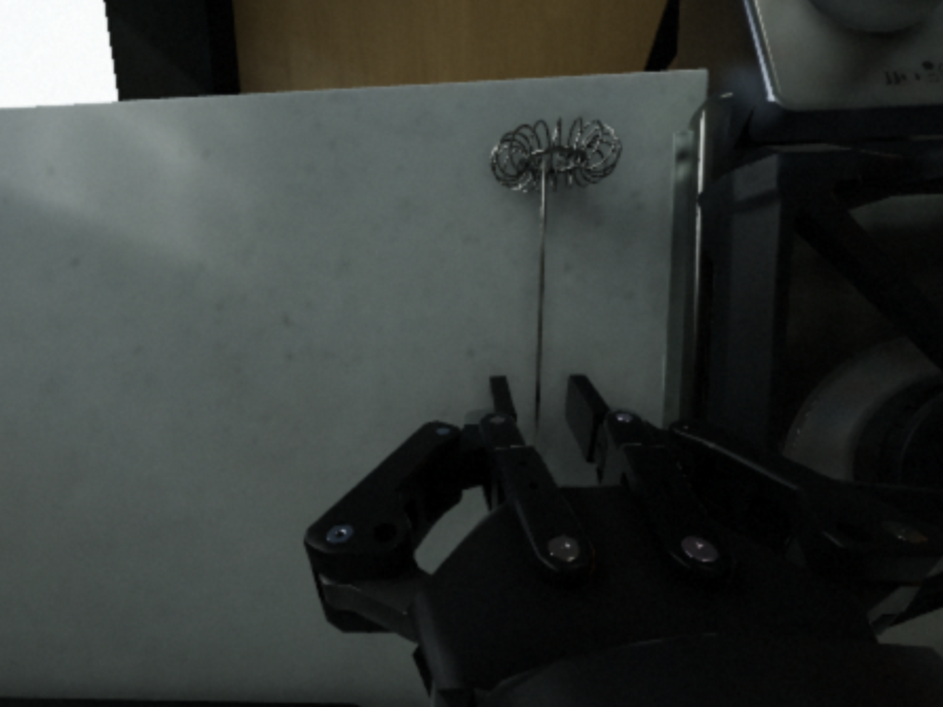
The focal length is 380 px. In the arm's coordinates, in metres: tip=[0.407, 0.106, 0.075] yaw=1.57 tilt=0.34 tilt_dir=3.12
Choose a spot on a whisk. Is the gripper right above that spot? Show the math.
Whisk: pixel (564, 148)
Where the gripper would land: (528, 391)
Offset right in the image ≈ 0.007 m
Offset up in the image ≈ 0.094 m
Image right, in the arm's axes = (cos(yaw), sin(yaw)) = (cos(1.57), sin(1.57)) = (0.001, 1.000)
Image up, in the arm's axes = (-sin(yaw), cos(yaw)) = (-1.000, 0.001)
Move = offset right × image right + offset up × image up = 0.007 × (0.001, 1.000) + 0.094 × (-1.000, 0.001) = (-0.094, 0.007) m
Goal = tip + move = (0.407, 0.106) + (-0.094, 0.007) = (0.313, 0.113) m
Distance to move = √((-0.094)² + 0.007²) = 0.094 m
Lined up (within 0.02 m)? 0.094 ≥ 0.02, so no
